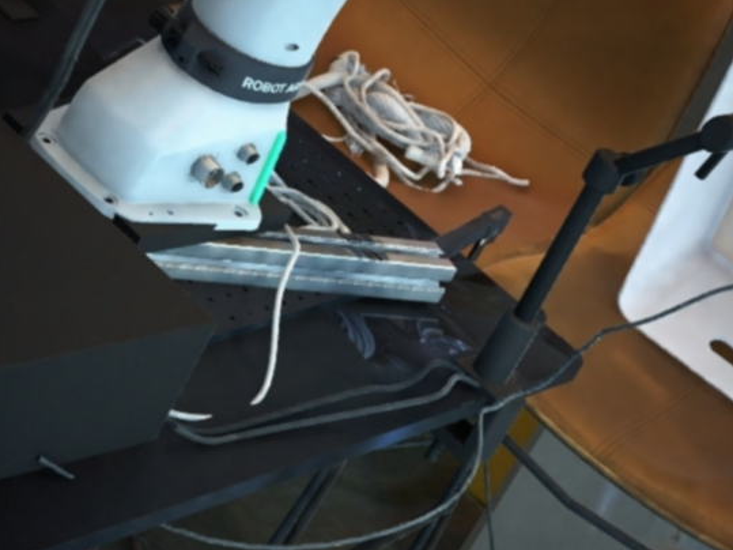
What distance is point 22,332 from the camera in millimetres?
2375

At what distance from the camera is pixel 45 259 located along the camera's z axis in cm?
247.6

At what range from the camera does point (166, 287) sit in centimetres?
252.5

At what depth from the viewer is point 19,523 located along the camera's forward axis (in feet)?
7.858

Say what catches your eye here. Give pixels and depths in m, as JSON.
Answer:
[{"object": "long white cord", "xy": [363, 106], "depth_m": 3.439}]

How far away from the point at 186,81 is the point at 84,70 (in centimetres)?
33.1

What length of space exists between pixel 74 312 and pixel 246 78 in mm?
362

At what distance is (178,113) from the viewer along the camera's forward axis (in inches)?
106.61

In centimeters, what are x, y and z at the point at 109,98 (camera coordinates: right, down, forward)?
(-20.9, -14.3, 271.3)

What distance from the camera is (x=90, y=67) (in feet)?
9.979

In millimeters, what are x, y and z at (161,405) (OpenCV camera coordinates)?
(-156, 99, 2540)

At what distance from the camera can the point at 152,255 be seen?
2758 mm

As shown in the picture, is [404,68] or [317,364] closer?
[317,364]

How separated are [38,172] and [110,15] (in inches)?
23.36

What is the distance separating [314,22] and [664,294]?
0.830 m

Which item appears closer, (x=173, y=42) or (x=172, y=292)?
(x=172, y=292)

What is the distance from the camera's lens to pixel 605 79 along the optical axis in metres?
3.586

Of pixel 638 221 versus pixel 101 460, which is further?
pixel 638 221
